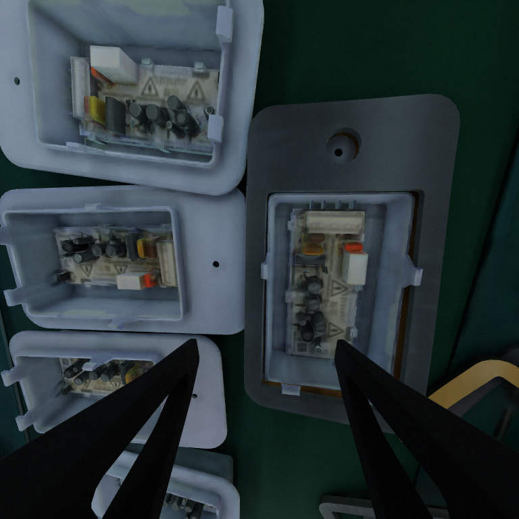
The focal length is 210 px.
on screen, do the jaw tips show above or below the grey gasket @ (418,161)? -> below
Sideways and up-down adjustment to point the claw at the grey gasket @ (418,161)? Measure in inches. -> right by 2.8 / up by 3.4
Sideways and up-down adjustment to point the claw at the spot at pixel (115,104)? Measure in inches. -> left by 3.7 / up by 4.7
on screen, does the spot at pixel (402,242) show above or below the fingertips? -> above
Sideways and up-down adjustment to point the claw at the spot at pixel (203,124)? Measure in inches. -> left by 1.6 / up by 4.3
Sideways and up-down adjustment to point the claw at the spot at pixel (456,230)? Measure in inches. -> right by 4.8 / up by 1.8
